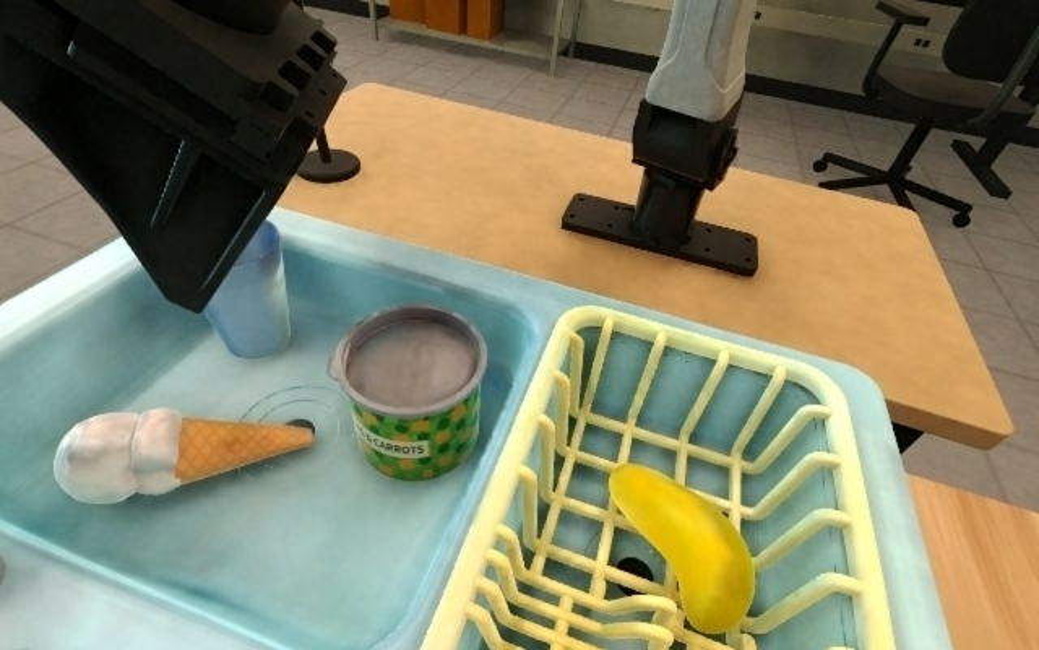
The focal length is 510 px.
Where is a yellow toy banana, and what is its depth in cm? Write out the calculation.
Position in the image: (721, 559)
Endpoints: (662, 555), (725, 515)
Size in the image = sqrt((725 - 662)**2 + (555 - 515)**2) = 75 px
True size ~ 3.0 cm
Depth = focal length * true size / size in the image = 510 * 3.0 / 75 = 20.4 cm
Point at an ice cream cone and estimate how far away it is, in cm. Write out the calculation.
Position in the image: (146, 439)
Endpoints: (175, 409), (188, 482)
Size in the image = sqrt((188 - 175)**2 + (482 - 409)**2) = 74 px
True size ~ 3.2 cm
Depth = focal length * true size / size in the image = 510 * 3.2 / 74 = 22.1 cm
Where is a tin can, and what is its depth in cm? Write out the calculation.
Position in the image: (444, 442)
Endpoints: (358, 441), (478, 429)
Size in the image = sqrt((478 - 358)**2 + (441 - 429)**2) = 121 px
True size ~ 5.6 cm
Depth = focal length * true size / size in the image = 510 * 5.6 / 121 = 23.6 cm
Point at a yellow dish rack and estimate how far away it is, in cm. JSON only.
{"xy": [463, 606], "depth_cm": 14.8}
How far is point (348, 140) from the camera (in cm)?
64.4
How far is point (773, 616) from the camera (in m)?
0.189
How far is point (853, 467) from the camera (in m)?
0.195
